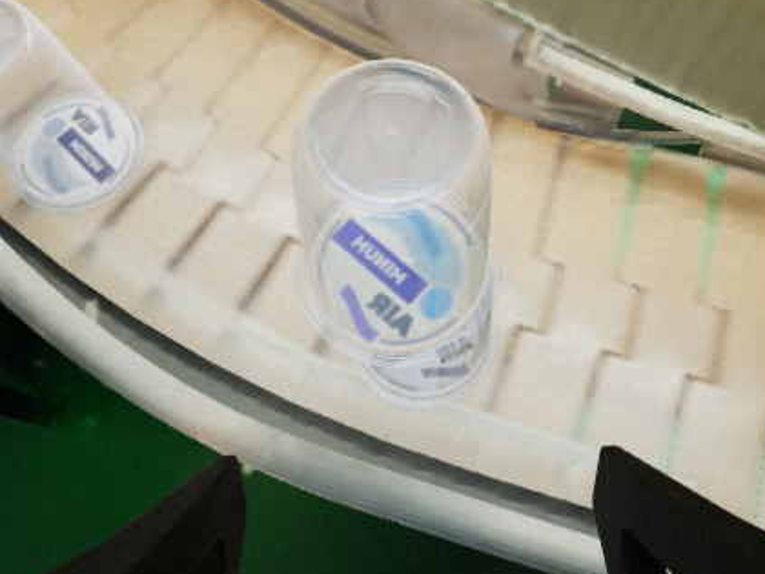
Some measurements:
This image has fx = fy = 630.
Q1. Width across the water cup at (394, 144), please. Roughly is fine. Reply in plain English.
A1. Around 2 inches across.

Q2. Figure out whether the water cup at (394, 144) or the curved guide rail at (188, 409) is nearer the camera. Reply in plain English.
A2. The water cup is nearer.

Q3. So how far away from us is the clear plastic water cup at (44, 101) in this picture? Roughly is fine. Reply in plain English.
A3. About 10 inches.

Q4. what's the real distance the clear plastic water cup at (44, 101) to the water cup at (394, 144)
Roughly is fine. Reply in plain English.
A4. About 7 inches, straight-line.

